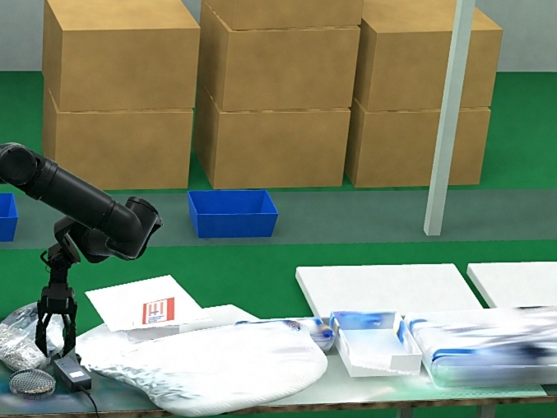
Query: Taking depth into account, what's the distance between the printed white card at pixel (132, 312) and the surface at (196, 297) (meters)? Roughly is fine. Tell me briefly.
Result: Best guess: 0.3 metres.
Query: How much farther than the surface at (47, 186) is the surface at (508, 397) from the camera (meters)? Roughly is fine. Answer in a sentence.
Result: Depth difference is 0.7 metres.
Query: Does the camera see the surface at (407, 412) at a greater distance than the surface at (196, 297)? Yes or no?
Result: Yes.
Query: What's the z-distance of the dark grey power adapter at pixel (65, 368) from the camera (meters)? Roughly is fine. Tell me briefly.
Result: About 4.2 metres from the camera.
